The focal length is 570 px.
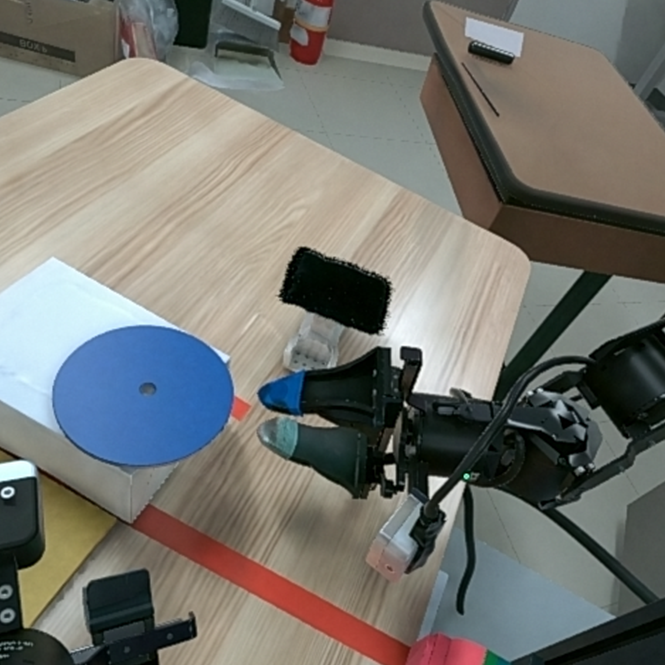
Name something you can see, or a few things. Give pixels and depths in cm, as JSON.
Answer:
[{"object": "disc", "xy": [85, 380], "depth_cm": 37.3}, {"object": "white box", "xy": [24, 348], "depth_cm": 38.3}]

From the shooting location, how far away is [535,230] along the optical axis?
37.42 inches

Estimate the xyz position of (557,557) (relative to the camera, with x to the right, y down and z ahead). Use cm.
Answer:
(53.9, 54.0, 131.5)

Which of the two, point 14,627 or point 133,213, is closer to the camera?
point 14,627

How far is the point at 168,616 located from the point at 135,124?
562 millimetres

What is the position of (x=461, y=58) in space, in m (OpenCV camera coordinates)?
(0.250, -0.525, 1.112)

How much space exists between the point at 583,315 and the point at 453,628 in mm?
1569

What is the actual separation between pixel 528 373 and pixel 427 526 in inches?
3.92

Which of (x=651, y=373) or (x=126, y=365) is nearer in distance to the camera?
(x=651, y=373)

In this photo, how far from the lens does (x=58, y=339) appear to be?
39.3 centimetres

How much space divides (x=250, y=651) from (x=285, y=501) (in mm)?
109

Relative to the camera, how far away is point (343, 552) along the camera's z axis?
0.43 metres

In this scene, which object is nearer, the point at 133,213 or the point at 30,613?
the point at 30,613

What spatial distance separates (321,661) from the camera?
374 millimetres

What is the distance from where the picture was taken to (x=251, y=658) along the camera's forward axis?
1.200 ft

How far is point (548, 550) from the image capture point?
132.0 cm

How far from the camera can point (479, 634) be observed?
2.080 feet

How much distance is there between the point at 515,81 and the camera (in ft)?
3.65
